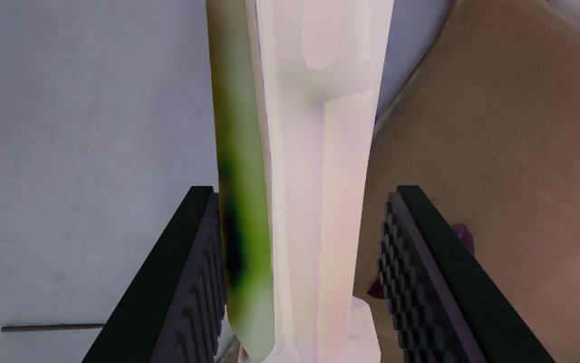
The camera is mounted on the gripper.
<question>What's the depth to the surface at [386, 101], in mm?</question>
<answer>136 mm</answer>
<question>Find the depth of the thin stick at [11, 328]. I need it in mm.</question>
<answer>188 mm</answer>
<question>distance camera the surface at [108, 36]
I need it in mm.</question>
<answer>126 mm</answer>
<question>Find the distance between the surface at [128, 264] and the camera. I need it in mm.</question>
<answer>171 mm</answer>
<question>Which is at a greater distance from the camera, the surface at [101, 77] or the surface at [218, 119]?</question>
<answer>the surface at [101, 77]</answer>
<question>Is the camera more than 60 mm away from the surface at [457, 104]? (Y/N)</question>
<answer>Y</answer>
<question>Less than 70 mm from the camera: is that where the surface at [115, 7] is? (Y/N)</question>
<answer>N</answer>
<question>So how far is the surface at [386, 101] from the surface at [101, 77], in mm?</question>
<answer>102 mm</answer>
